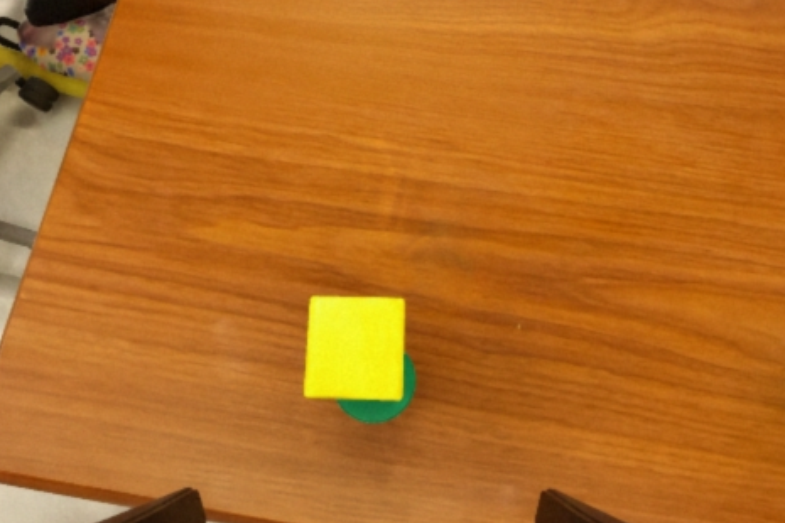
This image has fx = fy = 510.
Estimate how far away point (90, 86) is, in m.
0.273
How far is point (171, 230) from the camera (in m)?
0.254
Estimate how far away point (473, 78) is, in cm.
27.4
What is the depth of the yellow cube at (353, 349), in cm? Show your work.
Actual size: about 3.0 cm
Edge pixels: (353, 399), (355, 297)
Size in the image = sqrt((355 - 353)^2 + (399 - 297)^2) = 102 px
Distance = focal length * actual size / size in the image = 510 * 3.0 / 102 = 15.0 cm
